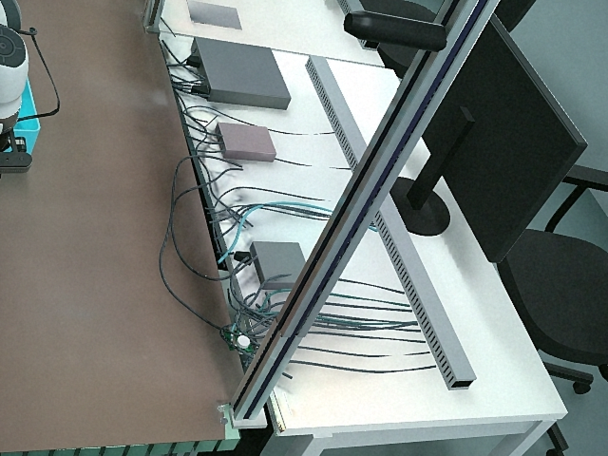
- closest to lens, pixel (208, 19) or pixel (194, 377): pixel (194, 377)
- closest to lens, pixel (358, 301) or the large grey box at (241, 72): pixel (358, 301)
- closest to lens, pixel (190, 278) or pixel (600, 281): pixel (190, 278)
